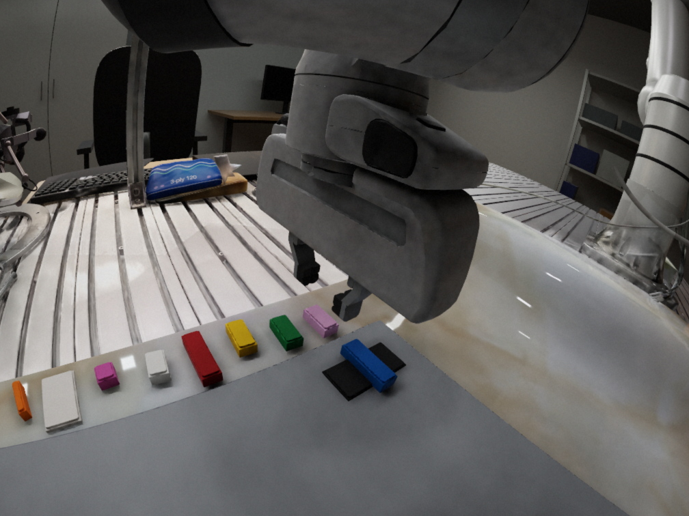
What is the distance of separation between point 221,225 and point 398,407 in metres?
0.34

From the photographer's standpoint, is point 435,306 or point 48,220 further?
point 48,220

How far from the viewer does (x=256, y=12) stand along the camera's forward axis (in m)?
0.06

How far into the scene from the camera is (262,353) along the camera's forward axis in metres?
0.23

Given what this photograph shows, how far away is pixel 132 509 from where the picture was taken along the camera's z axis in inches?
3.74

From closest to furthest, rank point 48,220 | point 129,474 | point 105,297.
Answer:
point 129,474 → point 105,297 → point 48,220

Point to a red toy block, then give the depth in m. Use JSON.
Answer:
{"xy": [207, 362], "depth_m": 0.195}

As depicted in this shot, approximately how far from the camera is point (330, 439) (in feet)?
0.56

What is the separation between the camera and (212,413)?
16.8 centimetres

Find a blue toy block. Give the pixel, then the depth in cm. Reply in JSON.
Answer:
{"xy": [377, 370], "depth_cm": 21.5}

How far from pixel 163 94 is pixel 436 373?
1.32 meters

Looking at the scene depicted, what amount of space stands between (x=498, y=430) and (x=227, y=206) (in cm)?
47.8

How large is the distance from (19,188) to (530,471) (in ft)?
2.13

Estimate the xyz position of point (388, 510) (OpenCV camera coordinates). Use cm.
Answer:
(2.5, 14.6, 13.1)

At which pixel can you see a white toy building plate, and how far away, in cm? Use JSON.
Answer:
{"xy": [57, 391], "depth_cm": 13.3}

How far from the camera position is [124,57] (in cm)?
74.7

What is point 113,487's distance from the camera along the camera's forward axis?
0.330 ft

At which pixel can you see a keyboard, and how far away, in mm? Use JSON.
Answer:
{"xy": [105, 183], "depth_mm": 444}

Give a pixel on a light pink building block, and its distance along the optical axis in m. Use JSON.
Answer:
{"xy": [309, 314], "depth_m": 0.268}

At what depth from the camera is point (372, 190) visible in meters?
0.15

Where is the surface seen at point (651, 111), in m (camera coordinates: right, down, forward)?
(0.553, -0.265, 0.297)

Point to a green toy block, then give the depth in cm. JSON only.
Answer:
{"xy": [288, 340], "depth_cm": 23.3}

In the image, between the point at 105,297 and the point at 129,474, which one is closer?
the point at 129,474
